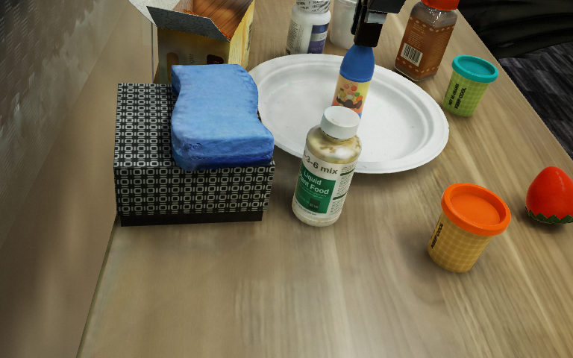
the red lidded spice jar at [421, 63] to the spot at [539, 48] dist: 0.978 m
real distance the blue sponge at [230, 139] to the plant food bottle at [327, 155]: 0.072 m
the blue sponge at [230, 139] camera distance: 0.346 m
